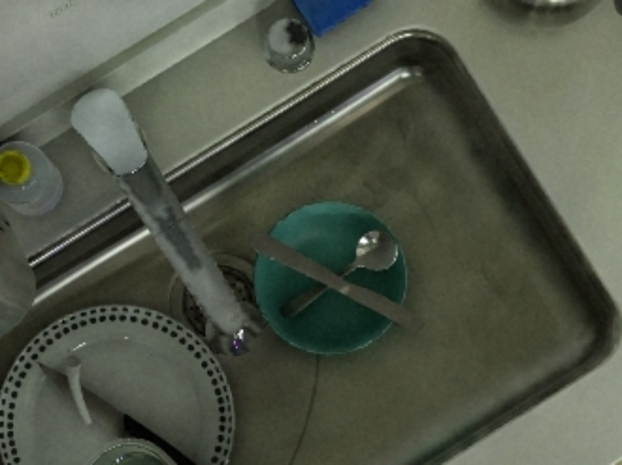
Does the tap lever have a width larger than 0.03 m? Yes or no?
Yes.
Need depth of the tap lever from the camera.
About 2.5 m.
